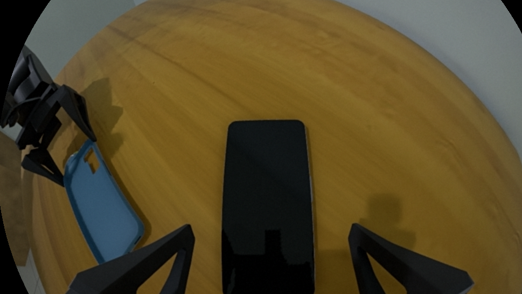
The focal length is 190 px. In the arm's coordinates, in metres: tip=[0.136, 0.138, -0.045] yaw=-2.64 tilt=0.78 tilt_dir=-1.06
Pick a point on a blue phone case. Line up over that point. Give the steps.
Blue phone case: at (91, 201)
Where the gripper would land: (271, 234)
Gap right in the picture ~ -0.214 m
Gap up in the picture ~ 0.015 m
Picture right, in the arm's axes = (cos(yaw), sin(yaw)) = (cos(-2.64), sin(-2.64)) = (-0.877, -0.481)
Picture up, in the arm's axes = (-sin(yaw), cos(yaw)) = (0.481, -0.877)
Move = gap right * picture right + gap up * picture up = -0.214 * (-0.877, -0.481) + 0.015 * (0.481, -0.877) = (0.195, 0.090) m
New position = tip + move = (0.136, 0.138) + (0.195, 0.090) = (0.331, 0.228) m
Length of the move = sqrt(0.195**2 + 0.090**2) = 0.215 m
Already lined up (within 0.02 m)? 0.215 >= 0.02, so no
